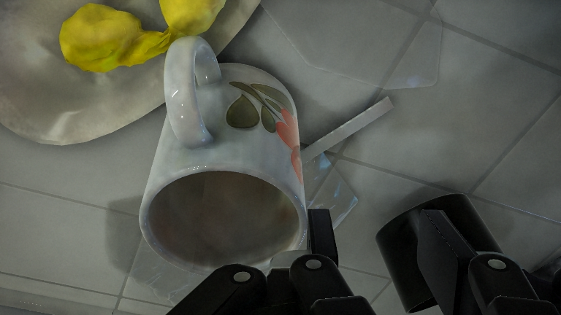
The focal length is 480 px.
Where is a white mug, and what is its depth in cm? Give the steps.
Position in the image: (247, 151)
Edge pixels: (157, 148), (302, 173)
Size in pixels = sqrt((302 - 157)^2 + (173 - 148)^2) = 147 px
Physical size: about 7.6 cm
Distance = focal length * physical size / size in pixels = 480 * 7.6 / 147 = 24.8 cm
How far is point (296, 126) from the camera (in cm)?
28.7
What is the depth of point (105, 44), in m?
0.246
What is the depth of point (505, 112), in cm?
32.3
